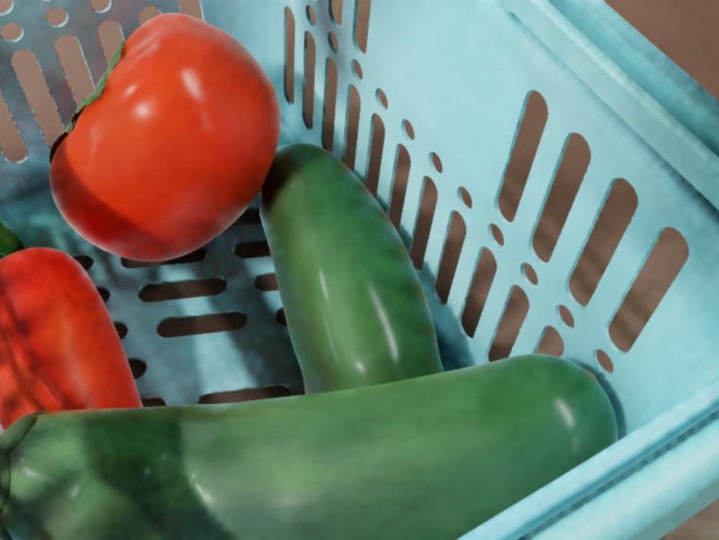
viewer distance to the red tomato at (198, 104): 265 mm.
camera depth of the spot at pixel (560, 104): 199 mm.
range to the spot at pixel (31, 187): 348 mm.
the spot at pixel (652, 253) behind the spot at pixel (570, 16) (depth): 147 mm.
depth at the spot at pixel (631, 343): 316 mm.
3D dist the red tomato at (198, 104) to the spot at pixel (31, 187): 121 mm.
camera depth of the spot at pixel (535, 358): 219 mm.
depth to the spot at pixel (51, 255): 279 mm.
